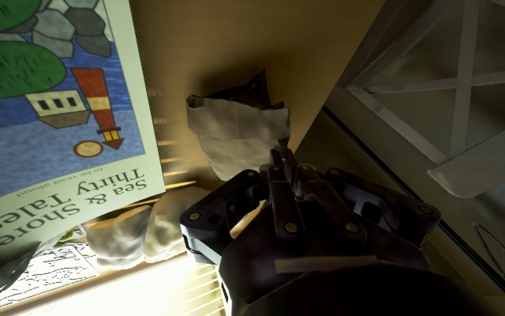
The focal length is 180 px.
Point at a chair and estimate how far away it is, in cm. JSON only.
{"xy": [473, 167], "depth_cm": 41.9}
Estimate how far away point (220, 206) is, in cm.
9.1
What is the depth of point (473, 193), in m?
0.415
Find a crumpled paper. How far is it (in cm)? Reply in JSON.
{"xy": [246, 137], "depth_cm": 14.9}
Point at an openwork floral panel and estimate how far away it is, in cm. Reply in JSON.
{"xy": [47, 258], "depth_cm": 19.3}
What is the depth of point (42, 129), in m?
0.098
